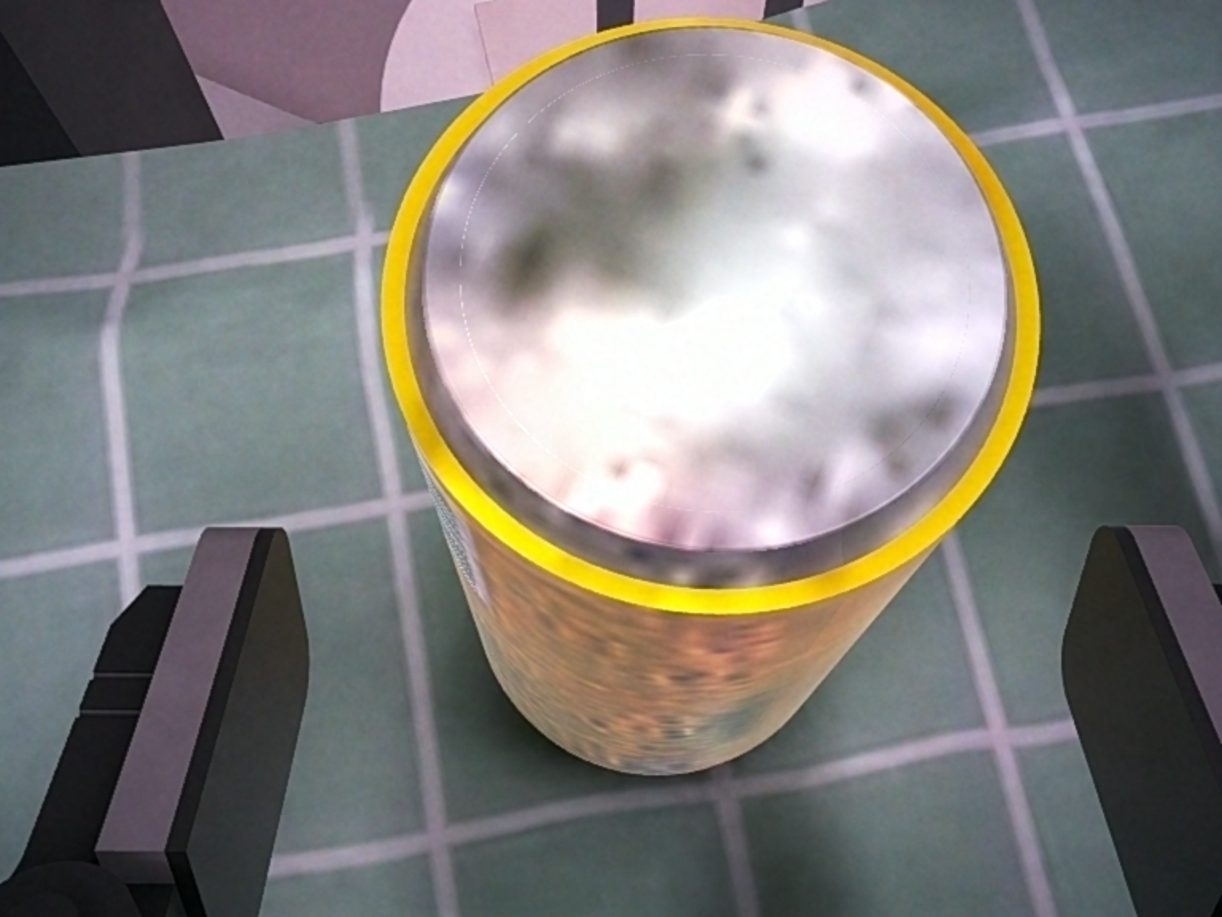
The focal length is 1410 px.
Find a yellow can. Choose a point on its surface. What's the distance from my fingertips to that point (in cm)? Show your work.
Where the fingertips would meet: pixel (687, 572), depth ~ 13.9 cm
Yellow can: pixel (791, 327), depth ~ 10.3 cm
Ahead = object depth - fingertip depth = 10.3 - 13.9 = -3.6 cm
Right of the fingertips ~ 0.6 cm
Down from the fingertips ~ -2.1 cm
Straight-line distance = sqrt(ahead**2 + right**2 + down**2) = sqrt((-3.6)**2 + 0.6**2 + (-2.1)**2) = 4.2 cm
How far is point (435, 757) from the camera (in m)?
0.19
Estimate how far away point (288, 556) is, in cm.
13.3
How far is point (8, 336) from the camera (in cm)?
21.4
